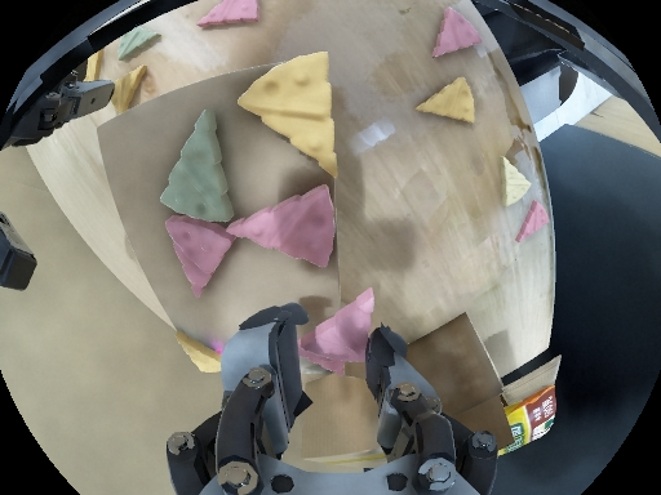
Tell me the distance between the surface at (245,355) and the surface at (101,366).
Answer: Around 11.0 inches, point to point.
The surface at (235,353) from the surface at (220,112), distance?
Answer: About 3.7 inches, straight-line.
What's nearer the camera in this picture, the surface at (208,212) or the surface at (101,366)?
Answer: The surface at (208,212), I think.
